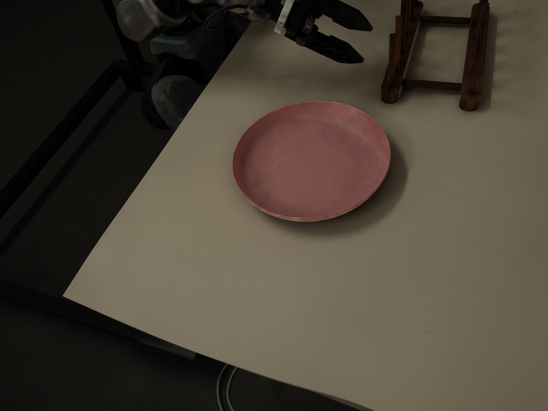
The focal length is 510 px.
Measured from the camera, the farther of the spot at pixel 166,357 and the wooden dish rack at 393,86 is the spot at pixel 166,357.
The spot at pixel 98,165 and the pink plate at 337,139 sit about 54.2 inches from each other.
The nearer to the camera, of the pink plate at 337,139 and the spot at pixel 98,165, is the pink plate at 337,139.
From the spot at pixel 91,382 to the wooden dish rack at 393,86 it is 43.6 inches.
